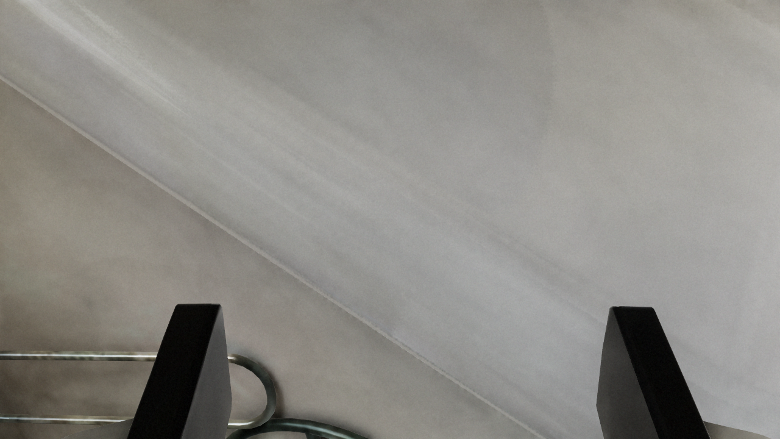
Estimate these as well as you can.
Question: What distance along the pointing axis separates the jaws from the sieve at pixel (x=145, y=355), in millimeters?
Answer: approximately 152mm

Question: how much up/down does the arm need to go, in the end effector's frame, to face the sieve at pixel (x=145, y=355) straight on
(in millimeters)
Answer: 118mm down

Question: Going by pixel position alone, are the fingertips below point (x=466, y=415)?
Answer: no

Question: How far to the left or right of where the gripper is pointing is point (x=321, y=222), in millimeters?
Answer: 24mm left

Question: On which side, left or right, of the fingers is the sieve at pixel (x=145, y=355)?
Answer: left

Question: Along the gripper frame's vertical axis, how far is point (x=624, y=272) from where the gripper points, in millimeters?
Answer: 56mm down

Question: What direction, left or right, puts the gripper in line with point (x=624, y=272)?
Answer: right

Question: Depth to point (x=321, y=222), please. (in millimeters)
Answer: approximately 271mm

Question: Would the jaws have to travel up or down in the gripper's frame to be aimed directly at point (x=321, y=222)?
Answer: down

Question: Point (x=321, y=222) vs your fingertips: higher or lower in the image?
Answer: higher

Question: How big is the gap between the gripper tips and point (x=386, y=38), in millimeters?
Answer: approximately 169mm

